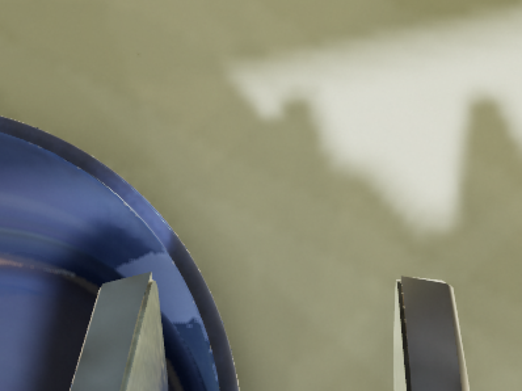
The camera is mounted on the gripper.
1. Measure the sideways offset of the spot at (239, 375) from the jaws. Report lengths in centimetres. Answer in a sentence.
To line the gripper up with the spot at (239, 375), it needs to move 1.2cm to the left.
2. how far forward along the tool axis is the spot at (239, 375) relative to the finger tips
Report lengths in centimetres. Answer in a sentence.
Along where the gripper points, the separation between its tips and the spot at (239, 375) is 4.9cm.
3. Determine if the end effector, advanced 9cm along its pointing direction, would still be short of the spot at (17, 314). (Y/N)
N.
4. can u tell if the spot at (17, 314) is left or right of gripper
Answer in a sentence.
Measured against the claw, the spot at (17, 314) lies left.
